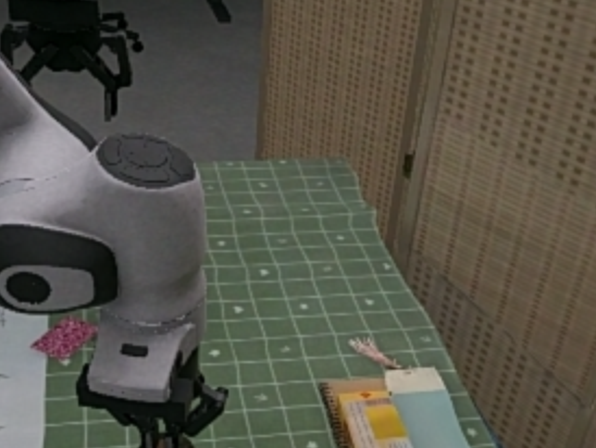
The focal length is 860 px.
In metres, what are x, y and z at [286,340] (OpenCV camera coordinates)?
(-0.017, 0.162, 1.182)

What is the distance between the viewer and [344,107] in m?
2.049

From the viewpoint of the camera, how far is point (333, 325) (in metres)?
1.222

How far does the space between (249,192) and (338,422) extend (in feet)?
2.064

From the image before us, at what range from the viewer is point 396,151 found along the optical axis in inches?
76.64

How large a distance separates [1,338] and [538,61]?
0.814 metres

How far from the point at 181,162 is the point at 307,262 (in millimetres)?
752

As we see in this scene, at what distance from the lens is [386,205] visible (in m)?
2.020

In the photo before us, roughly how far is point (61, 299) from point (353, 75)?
4.784ft

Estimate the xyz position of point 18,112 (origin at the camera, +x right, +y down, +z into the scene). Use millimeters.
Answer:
(-217, -86, 674)

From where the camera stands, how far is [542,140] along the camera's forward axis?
3.998ft

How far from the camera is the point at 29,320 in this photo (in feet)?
3.854

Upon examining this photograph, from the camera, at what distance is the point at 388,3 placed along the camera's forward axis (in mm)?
1859

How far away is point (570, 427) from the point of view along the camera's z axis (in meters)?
1.300
